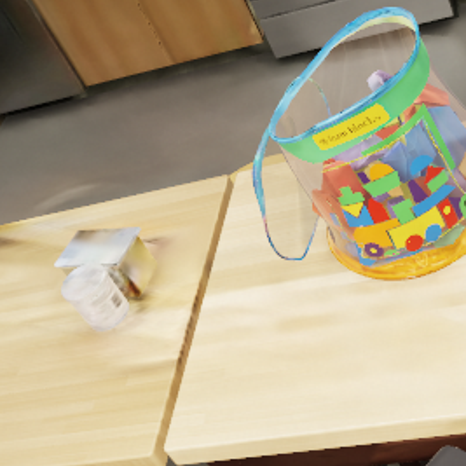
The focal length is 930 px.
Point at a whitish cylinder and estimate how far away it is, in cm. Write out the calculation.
Location: (107, 304)
Edge pixels: (73, 271), (120, 321)
Span in the image = √((120 - 73)² + (321 - 271)²) = 69 px
Physical span ≈ 10.9 cm
Depth = focal length · physical span / span in the image = 930 · 10.9 / 69 = 146.9 cm
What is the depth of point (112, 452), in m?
1.327
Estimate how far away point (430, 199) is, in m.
1.260
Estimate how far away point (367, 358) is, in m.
1.272
